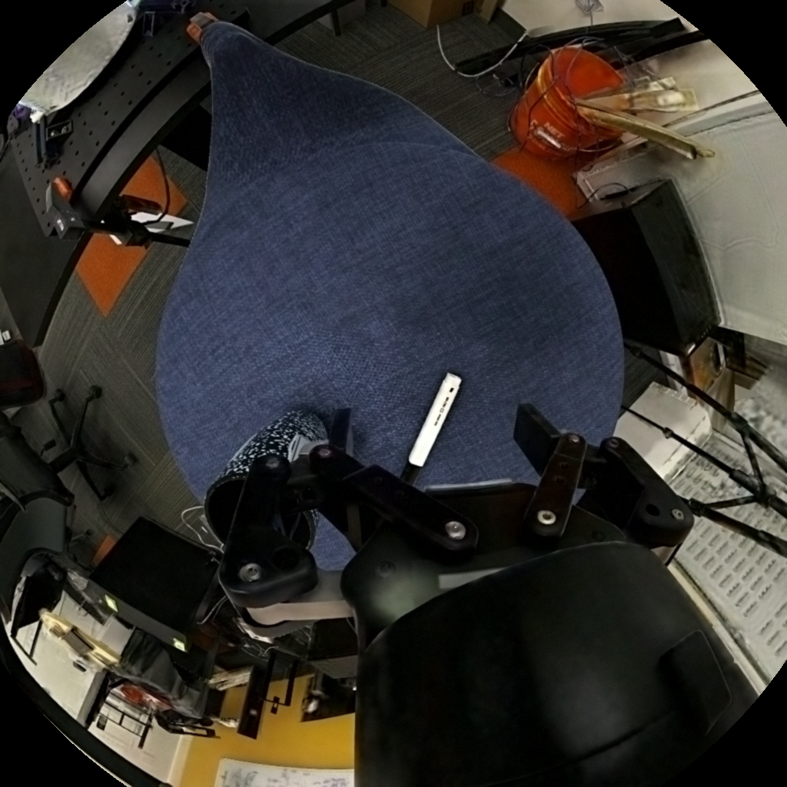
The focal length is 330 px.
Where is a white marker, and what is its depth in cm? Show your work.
Pixel: (434, 427)
Edges: (415, 464), (455, 375)
Size in pixels = √((455 - 415)² + (464 - 375)²) = 98 px
Real size ≈ 10.7 cm
Depth = focal length × real size / size in pixels = 330 × 10.7 / 98 = 36.0 cm
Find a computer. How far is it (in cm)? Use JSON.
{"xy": [141, 583], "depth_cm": 94.9}
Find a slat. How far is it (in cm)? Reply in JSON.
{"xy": [632, 126], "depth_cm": 42.0}
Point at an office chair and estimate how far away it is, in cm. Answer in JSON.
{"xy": [49, 508], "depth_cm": 66.1}
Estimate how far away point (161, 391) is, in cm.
33.4
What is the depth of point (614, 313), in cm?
32.7
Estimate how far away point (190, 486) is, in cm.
37.7
